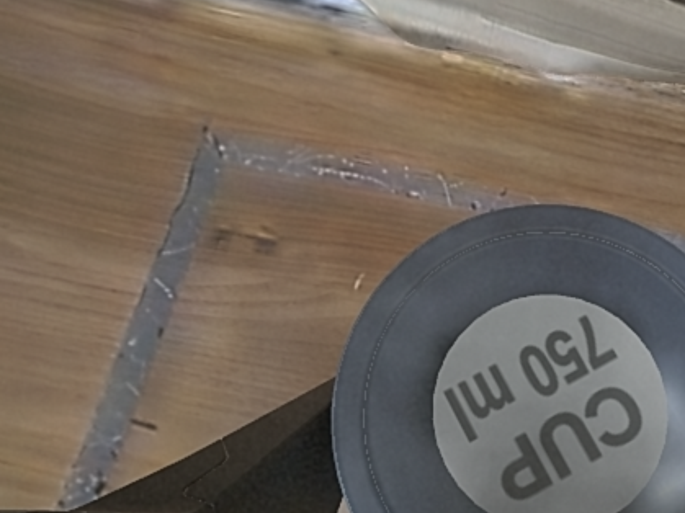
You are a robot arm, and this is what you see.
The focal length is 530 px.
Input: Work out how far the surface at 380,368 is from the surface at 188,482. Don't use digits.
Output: Three centimetres.
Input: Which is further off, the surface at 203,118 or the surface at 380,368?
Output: The surface at 203,118.
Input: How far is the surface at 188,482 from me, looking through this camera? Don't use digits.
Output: Seven centimetres.
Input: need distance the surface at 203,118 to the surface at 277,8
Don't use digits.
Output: Nine centimetres.
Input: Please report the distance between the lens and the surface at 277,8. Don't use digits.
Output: Thirty-seven centimetres.
